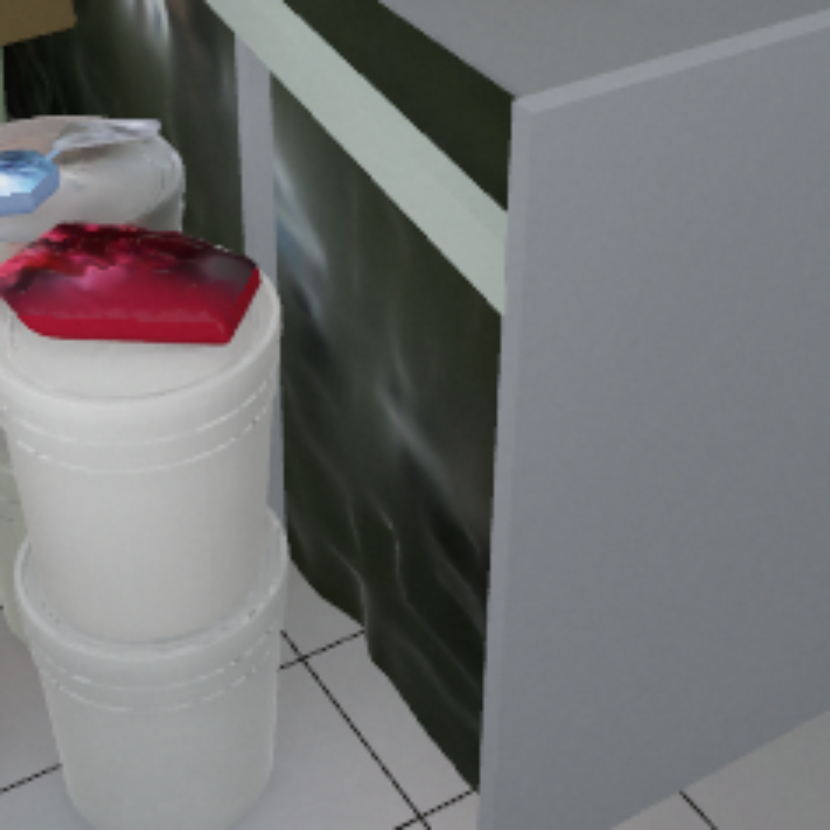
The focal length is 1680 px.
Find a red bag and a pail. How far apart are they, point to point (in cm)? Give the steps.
Red bag: at (47, 278), depth ≈ 181.8 cm
Pail: at (166, 457), depth ≈ 174.6 cm
Gap in the image plane ≈ 22.8 cm
Depth gap = 181.8 − 174.6 = 7.2 cm
Straight-line distance = √(gap in the image plane² + depth gap²) = √(22.8² + 7.2²) = 23.9 cm
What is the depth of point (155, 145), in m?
2.182
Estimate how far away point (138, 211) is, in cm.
204.3
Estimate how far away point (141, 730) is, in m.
1.947
